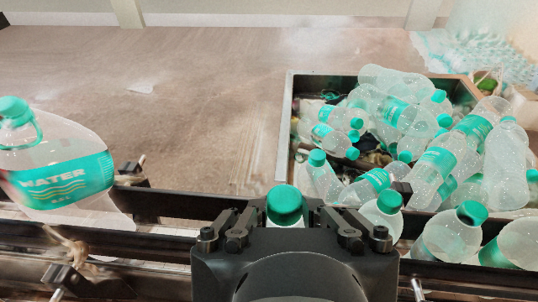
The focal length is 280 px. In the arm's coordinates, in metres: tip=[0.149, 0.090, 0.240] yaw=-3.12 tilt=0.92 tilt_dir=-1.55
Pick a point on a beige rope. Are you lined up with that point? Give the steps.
Beige rope: at (65, 242)
Where the gripper would land if it went straight down: (280, 283)
Gap right in the picture ≈ -0.331 m
Gap up in the picture ≈ 0.062 m
Picture right, in the arm's axes = (cos(yaw), sin(yaw)) = (cos(-3.12), sin(-3.12)) = (-1.000, -0.022)
Picture up, in the arm's axes = (-sin(yaw), cos(yaw)) = (0.022, -1.000)
Move = gap right · picture right + gap up · picture up = -0.331 · (-1.000, -0.022) + 0.062 · (0.022, -1.000) = (0.332, -0.055) m
Goal = tip + move = (0.149, 0.090) + (0.332, -0.055) = (0.481, 0.035) m
Length of the move = √(0.332² + (-0.055)²) = 0.337 m
Lined up (within 0.02 m)? 0.337 ≥ 0.02, so no
